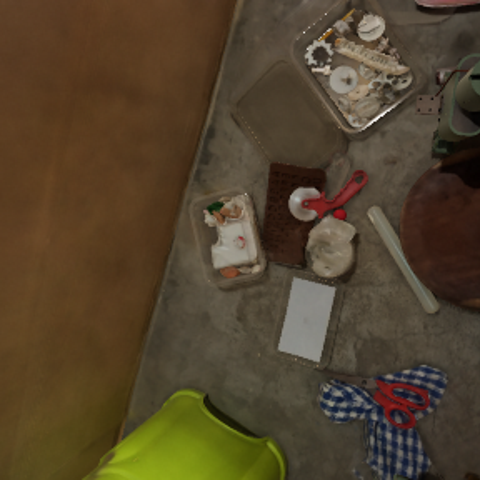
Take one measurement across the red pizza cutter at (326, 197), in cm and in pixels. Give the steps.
Actual span ~ 15.4 cm
Edge pixels: (290, 209), (364, 186)
Span in pixels = sqrt((364 - 290)**2 + (209 - 186)**2) = 77 px
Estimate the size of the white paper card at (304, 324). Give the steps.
Actual span ~ 16.1 cm
Edge pixels: (298, 356), (314, 282)
Span in pixels = sqrt((314 - 298)**2 + (356 - 282)**2) = 76 px
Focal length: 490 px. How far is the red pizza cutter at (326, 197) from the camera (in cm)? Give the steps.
Depth = focal length * actual span / span in pixels = 490 * 15.4 / 77 = 98.0 cm
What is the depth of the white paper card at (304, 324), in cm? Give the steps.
Depth = focal length * actual span / span in pixels = 490 * 16.1 / 76 = 103.8 cm
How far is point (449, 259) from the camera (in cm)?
86.1
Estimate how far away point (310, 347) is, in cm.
100.6
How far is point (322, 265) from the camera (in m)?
0.936
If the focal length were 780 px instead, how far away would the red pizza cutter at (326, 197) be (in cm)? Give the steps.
Depth = focal length * actual span / span in pixels = 780 * 15.4 / 77 = 156.0 cm
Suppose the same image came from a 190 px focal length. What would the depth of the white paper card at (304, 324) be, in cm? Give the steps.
Depth = focal length * actual span / span in pixels = 190 * 16.1 / 76 = 40.3 cm
